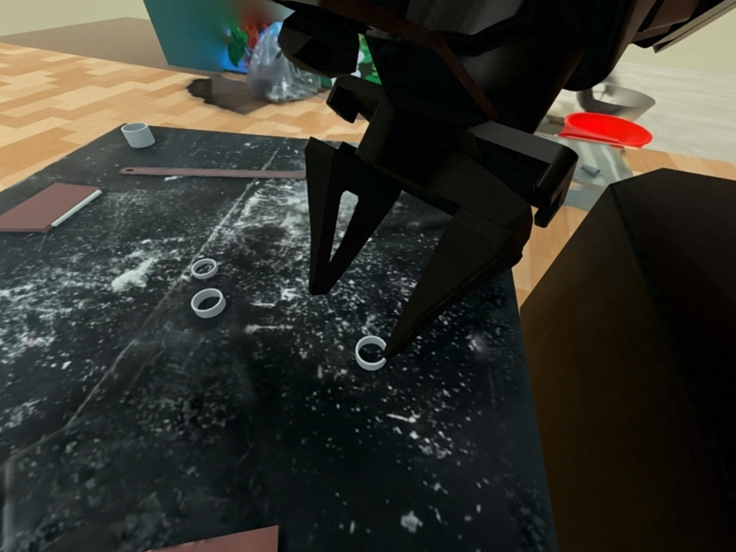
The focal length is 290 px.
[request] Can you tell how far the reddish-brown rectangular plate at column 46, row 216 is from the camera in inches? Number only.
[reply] 10
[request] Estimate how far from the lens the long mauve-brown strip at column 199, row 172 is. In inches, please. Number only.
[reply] 13
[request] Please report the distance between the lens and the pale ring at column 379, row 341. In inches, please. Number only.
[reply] 7
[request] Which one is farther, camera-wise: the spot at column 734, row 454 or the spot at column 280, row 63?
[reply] spot at column 280, row 63
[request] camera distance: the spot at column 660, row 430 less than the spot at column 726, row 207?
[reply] yes
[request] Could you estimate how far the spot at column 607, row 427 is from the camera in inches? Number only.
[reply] 8
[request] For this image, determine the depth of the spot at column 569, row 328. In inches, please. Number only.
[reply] 11
